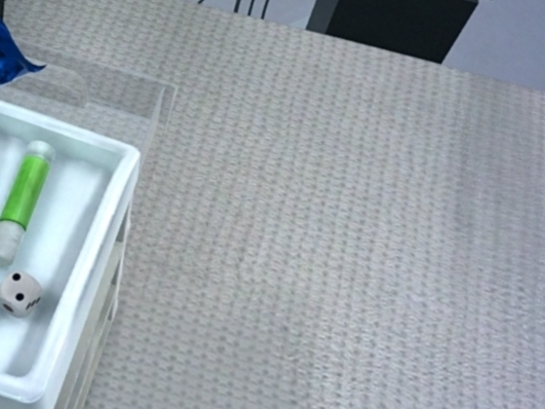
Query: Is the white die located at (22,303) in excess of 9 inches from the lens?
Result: Yep
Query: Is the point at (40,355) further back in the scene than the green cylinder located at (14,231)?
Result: Nope
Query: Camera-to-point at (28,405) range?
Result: 12.3 inches
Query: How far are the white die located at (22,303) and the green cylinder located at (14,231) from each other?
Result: 1.6 inches
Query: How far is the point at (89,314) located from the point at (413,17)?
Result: 22.5 inches
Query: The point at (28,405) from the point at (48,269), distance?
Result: 3.7 inches
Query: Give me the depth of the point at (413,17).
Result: 34.9 inches
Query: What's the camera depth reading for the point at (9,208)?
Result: 15.3 inches
